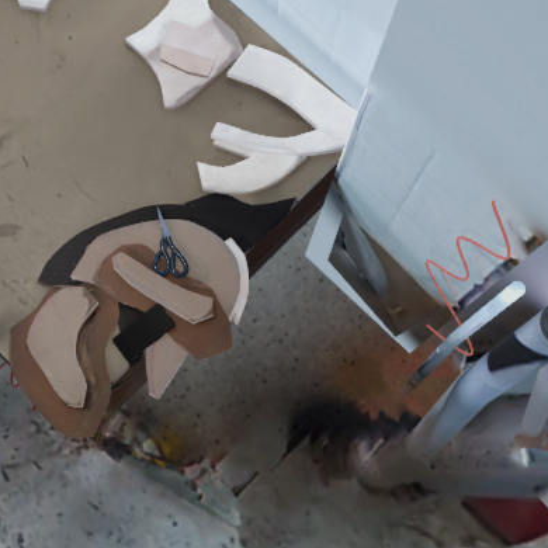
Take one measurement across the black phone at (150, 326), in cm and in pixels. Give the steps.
True span ~ 16.2 cm
Edges: (120, 351), (167, 313)
Span in the image = sqrt((167 - 120)**2 + (351 - 313)**2) = 60 px
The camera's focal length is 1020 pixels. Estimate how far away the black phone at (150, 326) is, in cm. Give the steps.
Distance = focal length * true span / span in the image = 1020 * 16.2 / 60 = 275.4 cm
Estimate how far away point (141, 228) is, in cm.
285.4
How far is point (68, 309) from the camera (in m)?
2.769
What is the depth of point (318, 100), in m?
3.023
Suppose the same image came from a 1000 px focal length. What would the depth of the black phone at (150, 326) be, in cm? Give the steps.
Distance = focal length * true span / span in the image = 1000 * 16.2 / 60 = 270.0 cm
